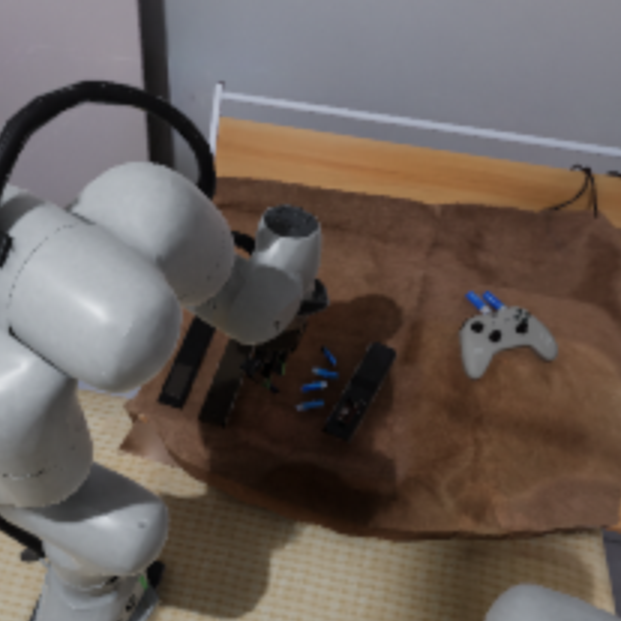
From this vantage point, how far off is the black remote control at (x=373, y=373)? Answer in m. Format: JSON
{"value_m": 1.26}
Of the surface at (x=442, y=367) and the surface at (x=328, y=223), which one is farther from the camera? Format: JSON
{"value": "surface at (x=328, y=223)"}
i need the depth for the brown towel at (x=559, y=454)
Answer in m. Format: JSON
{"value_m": 1.23}
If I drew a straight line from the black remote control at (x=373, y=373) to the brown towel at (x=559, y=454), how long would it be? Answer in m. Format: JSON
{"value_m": 0.32}
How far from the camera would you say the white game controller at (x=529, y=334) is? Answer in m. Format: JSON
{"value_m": 1.28}
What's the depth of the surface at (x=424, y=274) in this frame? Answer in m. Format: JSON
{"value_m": 1.40}
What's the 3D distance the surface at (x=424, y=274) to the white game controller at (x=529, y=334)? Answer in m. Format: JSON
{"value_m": 0.22}
